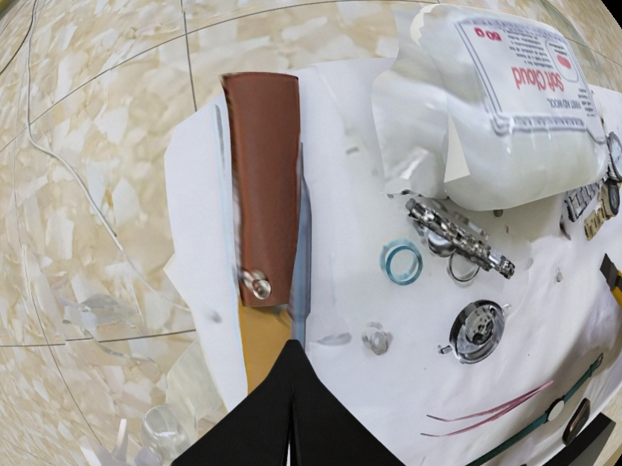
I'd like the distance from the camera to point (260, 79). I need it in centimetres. Estimated at 10.0 cm.
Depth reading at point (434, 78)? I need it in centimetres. Point (434, 78) sits about 8.1 cm away.
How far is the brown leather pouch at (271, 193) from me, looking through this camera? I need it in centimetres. About 10.2 cm.
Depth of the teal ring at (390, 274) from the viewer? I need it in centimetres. The teal ring at (390, 274) sits about 11.5 cm away.
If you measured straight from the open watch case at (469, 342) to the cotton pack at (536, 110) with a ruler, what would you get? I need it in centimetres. My estimate is 11.6 cm.
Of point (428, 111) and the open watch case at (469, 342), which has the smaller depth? It looks like point (428, 111) is nearer.
